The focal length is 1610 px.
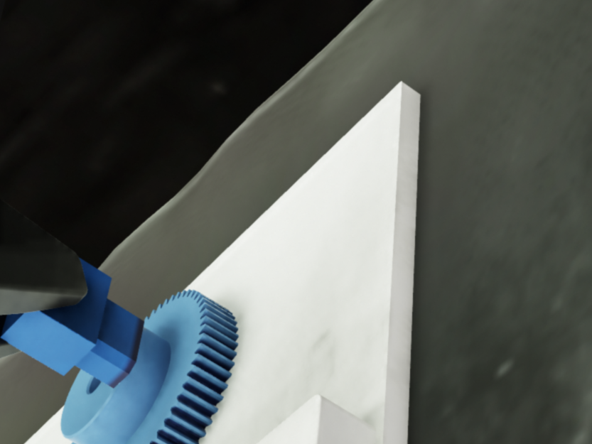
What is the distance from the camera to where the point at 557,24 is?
35.3 centimetres

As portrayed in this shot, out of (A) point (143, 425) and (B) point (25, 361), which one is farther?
(B) point (25, 361)

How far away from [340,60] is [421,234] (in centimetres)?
11.7

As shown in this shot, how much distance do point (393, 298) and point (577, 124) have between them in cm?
5.2

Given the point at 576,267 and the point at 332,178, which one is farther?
the point at 332,178

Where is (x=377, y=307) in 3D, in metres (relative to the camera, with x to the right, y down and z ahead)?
(0.017, 0.018, 0.337)

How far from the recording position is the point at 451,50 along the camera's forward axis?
395 millimetres

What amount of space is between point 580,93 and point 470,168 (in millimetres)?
34

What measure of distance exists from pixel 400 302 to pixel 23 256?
79 millimetres

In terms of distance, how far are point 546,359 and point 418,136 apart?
0.363 feet

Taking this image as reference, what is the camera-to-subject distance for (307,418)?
0.303m

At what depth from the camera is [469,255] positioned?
12.95 inches

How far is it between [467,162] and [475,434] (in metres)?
0.082

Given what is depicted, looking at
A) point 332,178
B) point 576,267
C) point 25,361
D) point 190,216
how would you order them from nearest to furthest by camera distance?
1. point 576,267
2. point 332,178
3. point 190,216
4. point 25,361

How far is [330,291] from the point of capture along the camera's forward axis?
0.362 meters

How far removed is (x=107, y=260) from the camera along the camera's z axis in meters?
0.537

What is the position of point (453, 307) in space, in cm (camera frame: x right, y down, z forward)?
(3.2, 1.7, 32.3)

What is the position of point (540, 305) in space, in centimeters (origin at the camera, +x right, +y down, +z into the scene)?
(4.5, 1.5, 29.5)

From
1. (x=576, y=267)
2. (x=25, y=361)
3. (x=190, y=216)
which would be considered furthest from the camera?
(x=25, y=361)

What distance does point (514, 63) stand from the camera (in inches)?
14.20

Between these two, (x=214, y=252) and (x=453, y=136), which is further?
(x=214, y=252)

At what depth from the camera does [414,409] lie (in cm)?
31.3

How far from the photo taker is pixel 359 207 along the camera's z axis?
373mm
